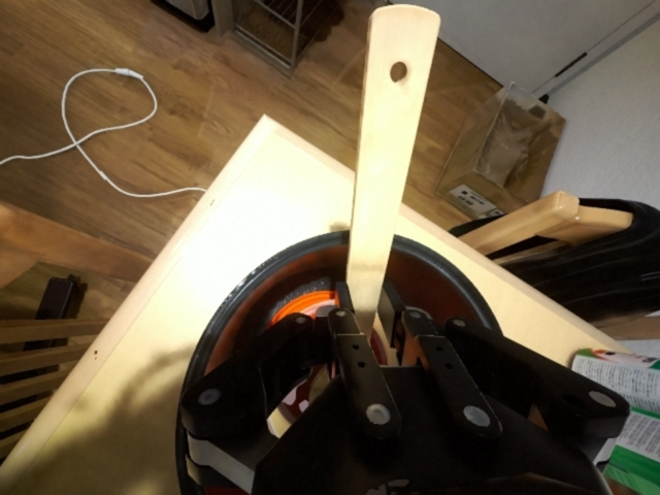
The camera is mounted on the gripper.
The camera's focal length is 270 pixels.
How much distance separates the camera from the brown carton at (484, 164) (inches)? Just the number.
47.6

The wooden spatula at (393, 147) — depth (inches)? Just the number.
4.8

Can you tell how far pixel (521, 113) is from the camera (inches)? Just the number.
52.0

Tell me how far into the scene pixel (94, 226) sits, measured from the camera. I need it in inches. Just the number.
38.1

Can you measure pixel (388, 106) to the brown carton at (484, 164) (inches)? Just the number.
51.7

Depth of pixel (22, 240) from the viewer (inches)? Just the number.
8.4

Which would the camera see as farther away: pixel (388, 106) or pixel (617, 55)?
pixel (617, 55)

